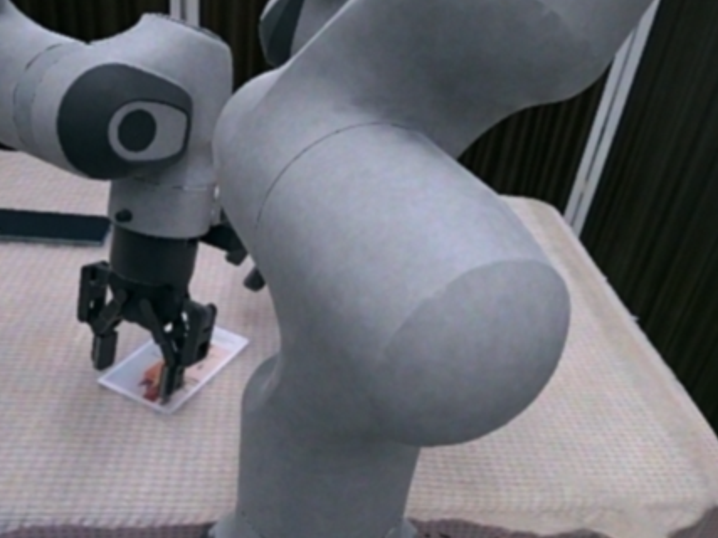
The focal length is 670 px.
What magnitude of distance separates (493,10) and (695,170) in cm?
120.9

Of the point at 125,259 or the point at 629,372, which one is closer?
the point at 125,259

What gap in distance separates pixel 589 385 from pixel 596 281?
0.865 feet

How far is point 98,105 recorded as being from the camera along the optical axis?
1.572ft

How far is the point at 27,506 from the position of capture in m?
0.584

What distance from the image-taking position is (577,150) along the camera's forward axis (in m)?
1.445

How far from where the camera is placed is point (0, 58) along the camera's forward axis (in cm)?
50.4

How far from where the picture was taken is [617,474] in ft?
2.224

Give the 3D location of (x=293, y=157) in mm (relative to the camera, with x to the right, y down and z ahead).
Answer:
(-29, -50, 303)

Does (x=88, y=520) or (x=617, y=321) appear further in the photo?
(x=617, y=321)

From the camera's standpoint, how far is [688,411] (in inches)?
30.55

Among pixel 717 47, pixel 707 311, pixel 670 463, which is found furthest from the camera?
pixel 707 311

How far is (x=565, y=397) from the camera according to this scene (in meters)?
0.773

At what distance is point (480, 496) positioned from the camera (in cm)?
63.7

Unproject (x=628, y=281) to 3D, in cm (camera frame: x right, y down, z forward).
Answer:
(61.2, 2.9, 146.3)

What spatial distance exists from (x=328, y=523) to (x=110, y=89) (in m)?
0.327

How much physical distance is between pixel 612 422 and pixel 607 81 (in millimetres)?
852
